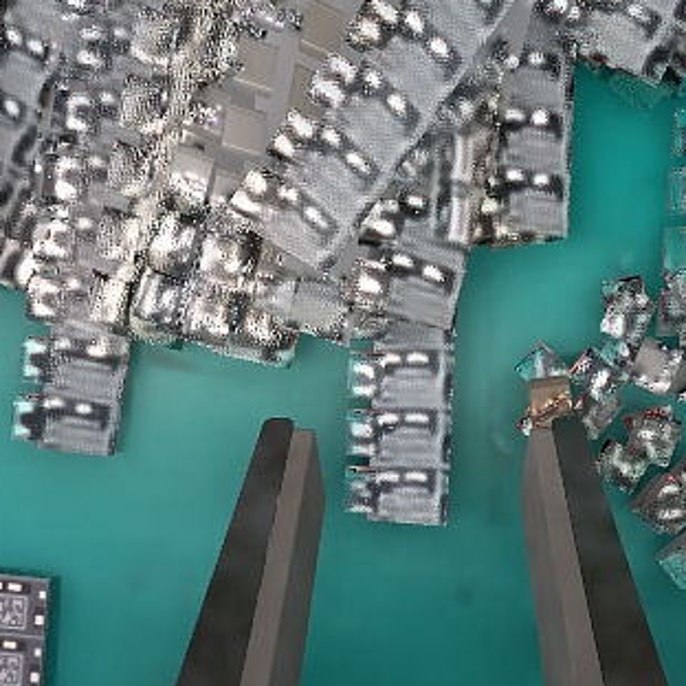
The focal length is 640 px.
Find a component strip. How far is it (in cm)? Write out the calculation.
Pixel: (407, 363)
Endpoints: (347, 412), (450, 417)
Span in the image = √((450 − 347)² + (417 − 412)²) = 103 px
True span ≈ 1.9 cm
Distance = focal length × true span ÷ span in the image = 640 × 1.9 ÷ 103 = 11.8 cm
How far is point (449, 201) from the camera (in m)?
0.11
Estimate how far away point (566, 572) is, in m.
0.07
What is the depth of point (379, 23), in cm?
9.9
